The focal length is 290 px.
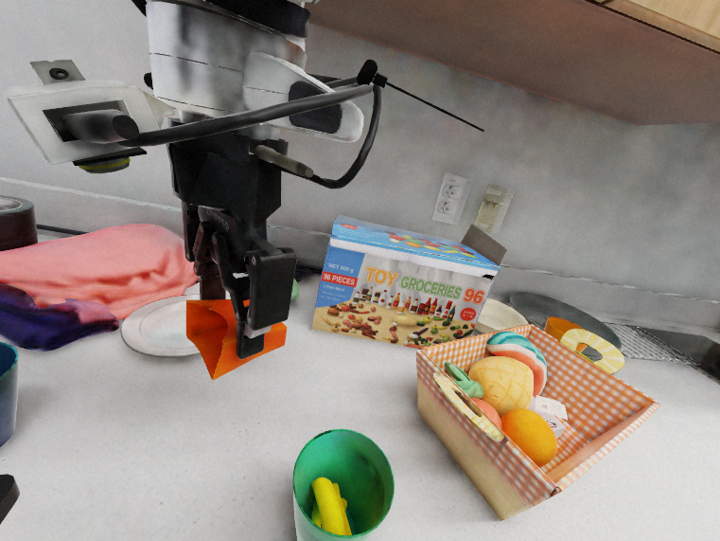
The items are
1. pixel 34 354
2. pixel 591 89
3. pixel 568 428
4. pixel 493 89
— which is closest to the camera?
pixel 34 354

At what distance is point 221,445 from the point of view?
12.24 inches

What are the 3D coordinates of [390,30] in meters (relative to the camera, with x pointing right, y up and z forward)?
(0.052, 0.398, 0.488)

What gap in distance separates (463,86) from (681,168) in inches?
24.97

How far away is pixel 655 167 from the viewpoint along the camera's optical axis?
0.726m

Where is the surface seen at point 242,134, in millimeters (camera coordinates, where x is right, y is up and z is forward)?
(-71, 83, 181)

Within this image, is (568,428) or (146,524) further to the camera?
(568,428)

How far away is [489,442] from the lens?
0.288 m

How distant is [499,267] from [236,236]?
409 mm

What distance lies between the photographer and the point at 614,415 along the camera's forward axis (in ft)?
1.292

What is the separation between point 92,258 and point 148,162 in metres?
0.225

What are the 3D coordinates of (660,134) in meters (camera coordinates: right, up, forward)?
(0.729, 0.329, 0.693)

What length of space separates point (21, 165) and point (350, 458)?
819mm

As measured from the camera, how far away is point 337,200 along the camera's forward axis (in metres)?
0.682

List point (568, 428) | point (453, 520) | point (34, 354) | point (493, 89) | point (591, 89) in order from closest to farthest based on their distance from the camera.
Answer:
point (453, 520) → point (34, 354) → point (568, 428) → point (591, 89) → point (493, 89)

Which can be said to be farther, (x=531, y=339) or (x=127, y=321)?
(x=531, y=339)

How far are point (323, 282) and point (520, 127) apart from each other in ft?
1.872

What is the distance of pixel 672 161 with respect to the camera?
725 millimetres

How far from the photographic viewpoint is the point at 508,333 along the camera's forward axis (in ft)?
1.401

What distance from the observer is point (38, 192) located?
1.966ft

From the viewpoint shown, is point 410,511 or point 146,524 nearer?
point 146,524

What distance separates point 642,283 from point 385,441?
3.282 feet

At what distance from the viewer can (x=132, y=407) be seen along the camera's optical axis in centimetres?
32.9
